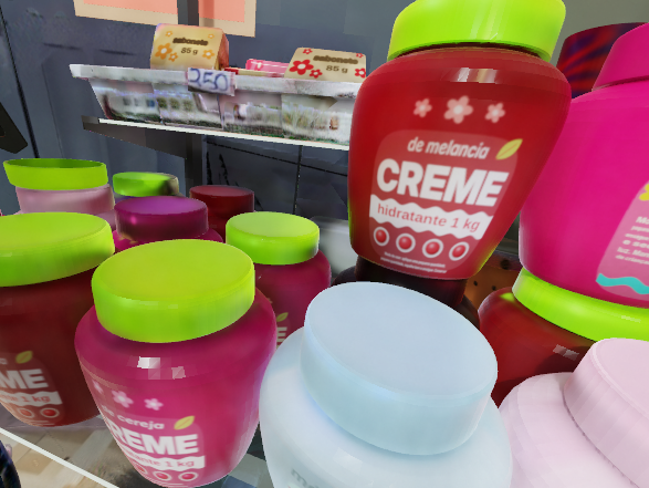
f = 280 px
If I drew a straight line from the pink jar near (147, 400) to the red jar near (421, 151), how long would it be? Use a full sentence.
The red jar near (421, 151) lies at a distance from the pink jar near (147, 400) of about 189 mm.
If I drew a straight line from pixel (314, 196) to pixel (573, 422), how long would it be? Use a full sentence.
Pixel (573, 422) lies at a distance from pixel (314, 196) of about 601 mm.
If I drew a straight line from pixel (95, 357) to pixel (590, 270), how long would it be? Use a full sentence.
Pixel (590, 270) lies at a distance from pixel (95, 357) of about 279 mm.
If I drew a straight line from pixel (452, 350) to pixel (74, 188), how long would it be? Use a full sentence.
Pixel (74, 188) lies at a distance from pixel (452, 350) of about 379 mm.
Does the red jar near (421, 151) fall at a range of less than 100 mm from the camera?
no
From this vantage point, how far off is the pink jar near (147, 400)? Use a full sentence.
The pink jar near (147, 400) is at a depth of 125 mm.
